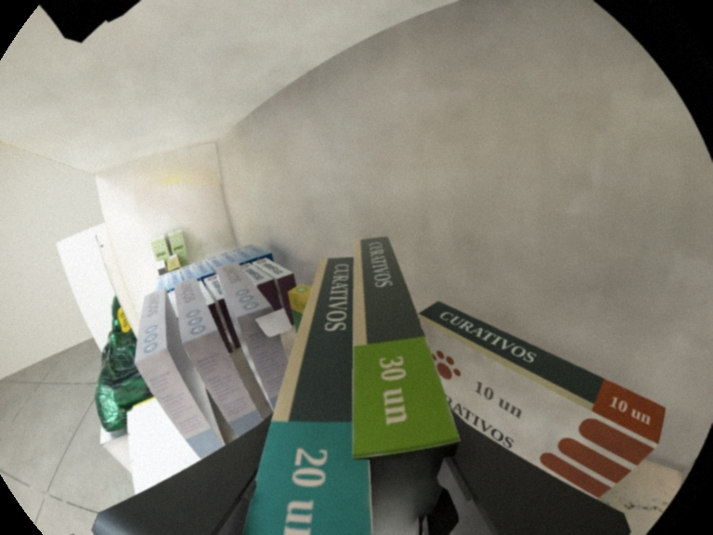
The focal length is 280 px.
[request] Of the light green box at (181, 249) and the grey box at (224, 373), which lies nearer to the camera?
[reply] The grey box.
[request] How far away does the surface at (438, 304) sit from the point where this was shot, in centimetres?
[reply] Approximately 16.8 centimetres.
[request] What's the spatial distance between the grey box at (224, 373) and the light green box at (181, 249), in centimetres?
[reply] Approximately 51.6 centimetres.
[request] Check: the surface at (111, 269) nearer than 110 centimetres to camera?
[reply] Yes.
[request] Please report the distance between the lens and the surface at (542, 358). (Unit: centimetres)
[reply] Approximately 10.8 centimetres.
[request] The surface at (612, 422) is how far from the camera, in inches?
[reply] Approximately 2.6 inches.
